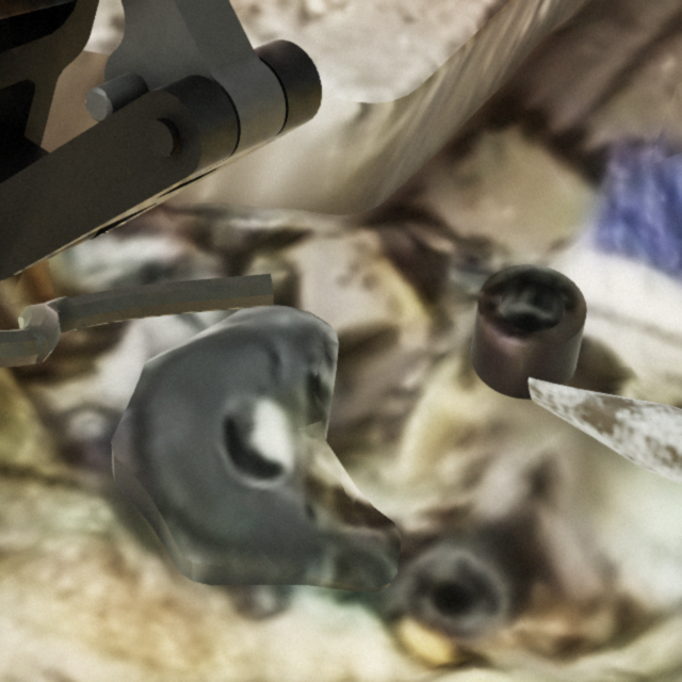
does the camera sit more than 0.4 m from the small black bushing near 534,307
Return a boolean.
true

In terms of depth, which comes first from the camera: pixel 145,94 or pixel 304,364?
pixel 145,94

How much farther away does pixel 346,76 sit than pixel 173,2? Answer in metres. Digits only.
0.203

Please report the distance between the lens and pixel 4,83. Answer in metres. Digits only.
0.327

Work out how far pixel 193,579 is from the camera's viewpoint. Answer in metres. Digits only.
0.484

